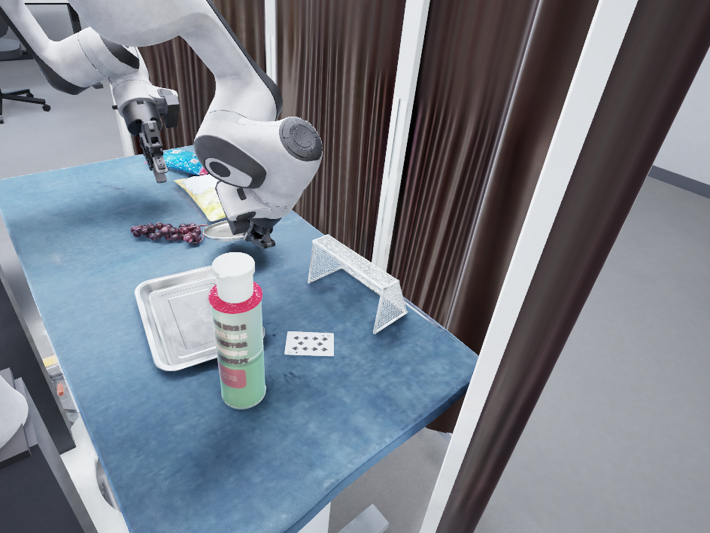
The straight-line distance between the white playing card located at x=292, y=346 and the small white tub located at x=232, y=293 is 0.26 m.
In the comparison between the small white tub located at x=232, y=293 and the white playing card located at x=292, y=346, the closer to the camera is the small white tub.
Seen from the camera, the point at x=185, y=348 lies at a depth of 0.79 m.
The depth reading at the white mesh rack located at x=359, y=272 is 0.83 m.
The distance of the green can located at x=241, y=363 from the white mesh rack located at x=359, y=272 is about 0.28 m.
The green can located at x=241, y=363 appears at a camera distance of 0.65 m.
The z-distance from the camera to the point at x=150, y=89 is 1.02 m.
